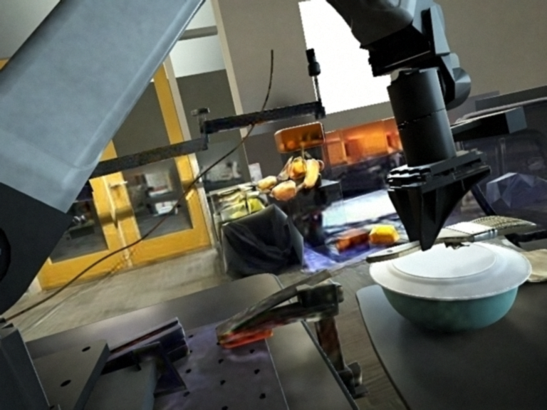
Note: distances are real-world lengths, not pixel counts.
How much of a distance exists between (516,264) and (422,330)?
0.459 feet

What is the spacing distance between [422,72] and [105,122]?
0.342 meters

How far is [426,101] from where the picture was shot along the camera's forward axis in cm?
38.0

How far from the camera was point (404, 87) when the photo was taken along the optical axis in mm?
384

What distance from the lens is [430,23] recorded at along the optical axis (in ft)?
1.161

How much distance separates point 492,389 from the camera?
328 millimetres

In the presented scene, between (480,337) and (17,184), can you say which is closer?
(17,184)

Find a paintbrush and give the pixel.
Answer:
(504,227)

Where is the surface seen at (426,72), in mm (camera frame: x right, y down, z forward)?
(173, -149, 377)

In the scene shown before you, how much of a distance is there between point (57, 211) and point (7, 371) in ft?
0.252

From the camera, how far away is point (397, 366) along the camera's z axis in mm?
383

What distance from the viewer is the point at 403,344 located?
41.8cm

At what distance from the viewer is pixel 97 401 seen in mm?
212

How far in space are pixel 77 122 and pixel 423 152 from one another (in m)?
0.356

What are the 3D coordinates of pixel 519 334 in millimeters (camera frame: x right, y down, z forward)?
(289, 152, 393)

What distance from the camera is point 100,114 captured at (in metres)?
0.172

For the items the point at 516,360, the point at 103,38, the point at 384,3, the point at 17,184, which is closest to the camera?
the point at 17,184

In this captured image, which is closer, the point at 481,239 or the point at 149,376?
the point at 149,376
